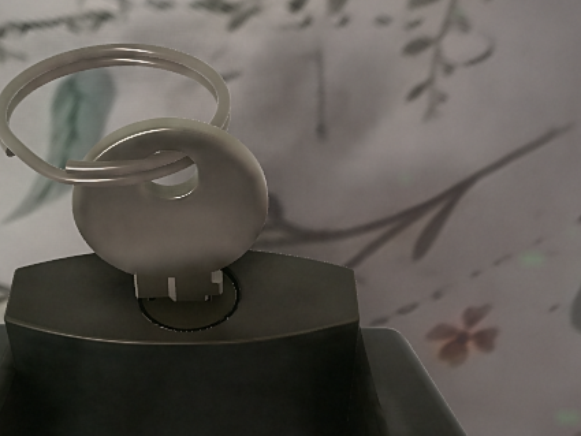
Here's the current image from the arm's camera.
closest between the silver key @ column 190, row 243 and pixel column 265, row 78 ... The silver key @ column 190, row 243.
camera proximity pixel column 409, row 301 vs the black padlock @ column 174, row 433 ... The black padlock @ column 174, row 433.
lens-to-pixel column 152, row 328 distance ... 3.6 inches.
